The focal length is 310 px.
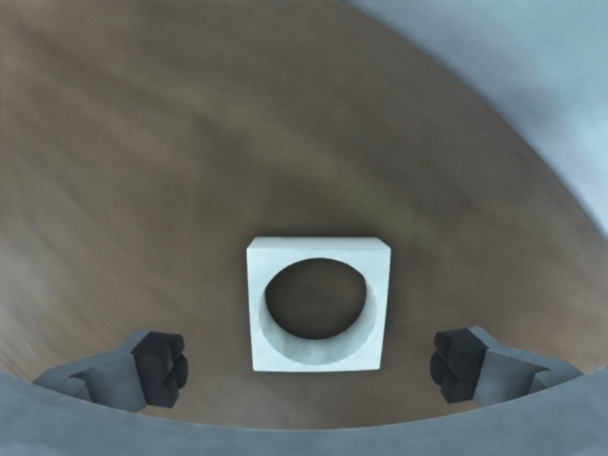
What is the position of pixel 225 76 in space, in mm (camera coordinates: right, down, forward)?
(-30, -59, 110)

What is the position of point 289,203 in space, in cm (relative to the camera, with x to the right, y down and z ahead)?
(-0.5, -0.9, 11.8)

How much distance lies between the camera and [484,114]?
0.113 meters

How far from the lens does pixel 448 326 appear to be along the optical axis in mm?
127

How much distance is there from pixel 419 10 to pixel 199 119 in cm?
9.8

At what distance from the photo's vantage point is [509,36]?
0.079 m

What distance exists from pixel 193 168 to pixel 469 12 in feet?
0.391

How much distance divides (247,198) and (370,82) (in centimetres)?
6.6

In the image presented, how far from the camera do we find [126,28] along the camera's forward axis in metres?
0.105

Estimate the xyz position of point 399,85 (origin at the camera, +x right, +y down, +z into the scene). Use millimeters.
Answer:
(38, -56, 111)

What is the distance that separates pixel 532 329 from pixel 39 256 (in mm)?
258

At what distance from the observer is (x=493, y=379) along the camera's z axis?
6.8cm

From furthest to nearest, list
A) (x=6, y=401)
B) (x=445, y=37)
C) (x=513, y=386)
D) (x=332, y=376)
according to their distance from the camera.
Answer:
(x=332, y=376), (x=445, y=37), (x=513, y=386), (x=6, y=401)

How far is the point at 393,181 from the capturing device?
11.7 cm

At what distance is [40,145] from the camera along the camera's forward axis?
11.2 centimetres

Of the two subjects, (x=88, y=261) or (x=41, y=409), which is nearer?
(x=41, y=409)

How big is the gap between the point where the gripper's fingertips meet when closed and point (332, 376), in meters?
0.049

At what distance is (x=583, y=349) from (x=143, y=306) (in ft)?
0.831

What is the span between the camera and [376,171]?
11.7 centimetres

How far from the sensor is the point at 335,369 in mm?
108

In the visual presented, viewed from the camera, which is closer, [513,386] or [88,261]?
[513,386]

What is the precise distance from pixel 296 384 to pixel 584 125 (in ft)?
0.549

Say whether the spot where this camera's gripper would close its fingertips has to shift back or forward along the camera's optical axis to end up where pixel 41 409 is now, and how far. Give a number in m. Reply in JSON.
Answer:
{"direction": "back", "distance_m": 0.059}

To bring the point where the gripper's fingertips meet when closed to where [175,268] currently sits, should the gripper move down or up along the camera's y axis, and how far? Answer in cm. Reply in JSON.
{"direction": "up", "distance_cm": 2.2}

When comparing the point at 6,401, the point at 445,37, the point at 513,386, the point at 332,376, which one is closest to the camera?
the point at 6,401

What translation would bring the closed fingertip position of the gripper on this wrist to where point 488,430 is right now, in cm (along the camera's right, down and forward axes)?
(2.4, -1.1, -5.8)

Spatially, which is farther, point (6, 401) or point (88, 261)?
point (88, 261)
